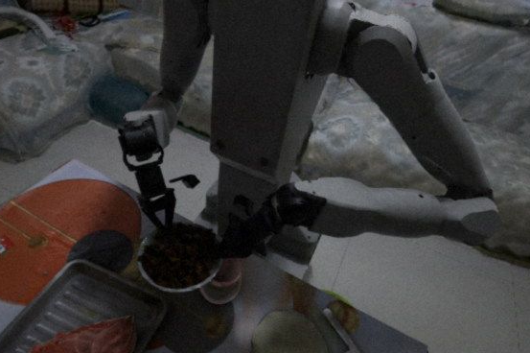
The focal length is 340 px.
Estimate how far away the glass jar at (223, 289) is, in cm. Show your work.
Real span: about 9.4 cm
Endpoints: (204, 296), (240, 285)
Span in pixels = sqrt((240 - 204)^2 + (296 - 285)^2) = 38 px
Depth = focal length * real span / span in pixels = 340 * 9.4 / 38 = 84.1 cm
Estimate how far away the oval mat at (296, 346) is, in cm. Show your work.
Real span: about 18.0 cm
Endpoints: (252, 346), (326, 346)
Span in pixels = 326 - 252 = 74 px
Depth = focal length * real span / span in pixels = 340 * 18.0 / 74 = 82.7 cm
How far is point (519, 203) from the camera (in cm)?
156.3
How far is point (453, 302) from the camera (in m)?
1.578
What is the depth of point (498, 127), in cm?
189.8
